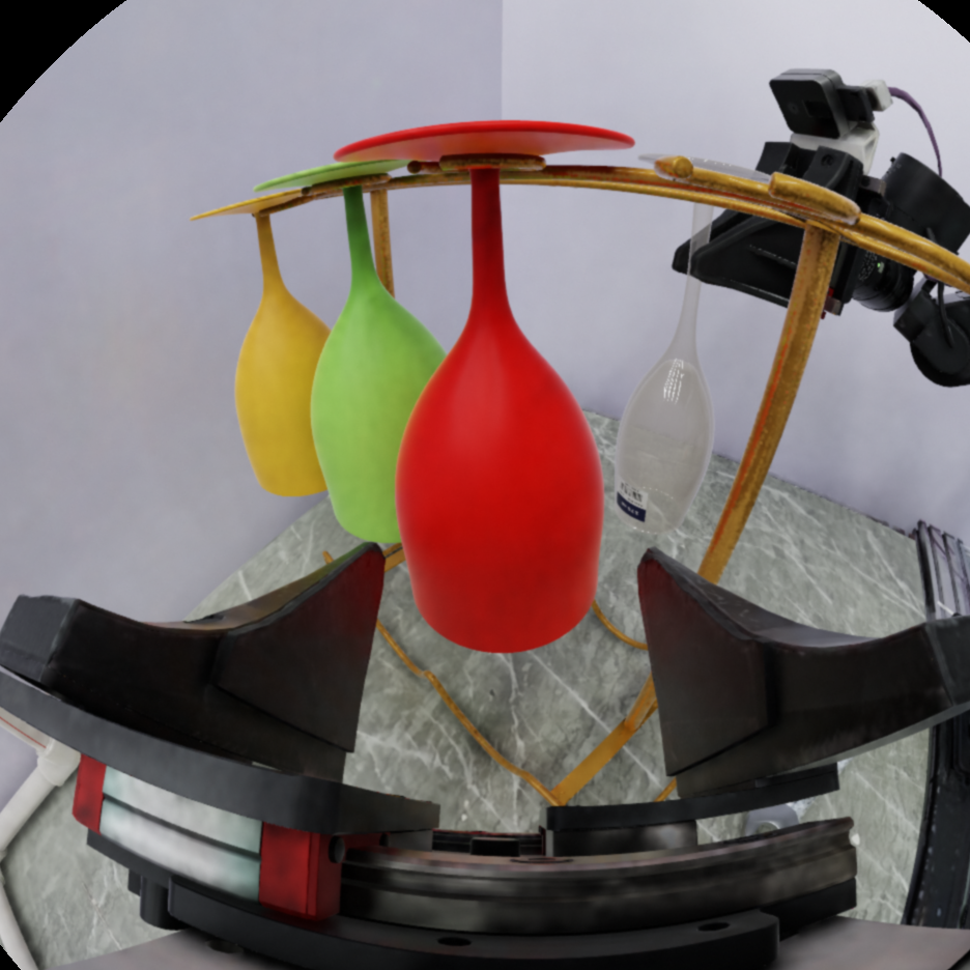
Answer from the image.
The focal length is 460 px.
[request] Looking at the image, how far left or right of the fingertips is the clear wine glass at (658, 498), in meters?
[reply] Right by 0.08 m
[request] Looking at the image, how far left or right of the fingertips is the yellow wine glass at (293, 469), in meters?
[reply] Left by 0.13 m
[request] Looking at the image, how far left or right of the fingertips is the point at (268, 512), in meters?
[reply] Left by 0.27 m
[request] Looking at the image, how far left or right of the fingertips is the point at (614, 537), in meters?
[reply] Right by 0.10 m
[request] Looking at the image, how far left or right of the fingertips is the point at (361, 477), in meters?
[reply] Left by 0.07 m
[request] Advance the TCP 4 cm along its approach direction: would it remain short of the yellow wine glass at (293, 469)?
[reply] Yes
